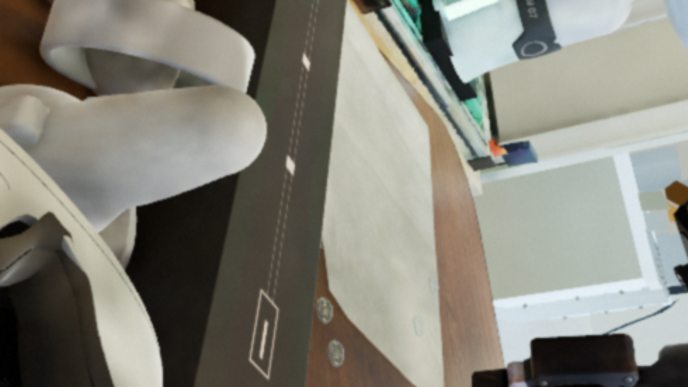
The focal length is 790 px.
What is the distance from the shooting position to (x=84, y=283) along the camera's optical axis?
0.697 feet

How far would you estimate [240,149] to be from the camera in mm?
255

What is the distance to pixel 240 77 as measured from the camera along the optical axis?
12.97 inches

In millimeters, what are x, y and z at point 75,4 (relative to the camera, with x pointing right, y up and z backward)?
(-107, 75, -305)

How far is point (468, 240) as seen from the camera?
3.451 feet

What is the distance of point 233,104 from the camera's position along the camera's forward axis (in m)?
0.251

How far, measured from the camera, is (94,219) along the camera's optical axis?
0.898ft

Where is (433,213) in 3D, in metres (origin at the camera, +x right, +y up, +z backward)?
(0.098, -0.021, -0.907)

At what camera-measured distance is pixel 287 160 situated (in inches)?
16.10

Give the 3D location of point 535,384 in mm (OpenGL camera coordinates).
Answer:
(117, -118, -514)

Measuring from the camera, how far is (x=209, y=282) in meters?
0.320

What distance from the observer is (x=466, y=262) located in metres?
1.016
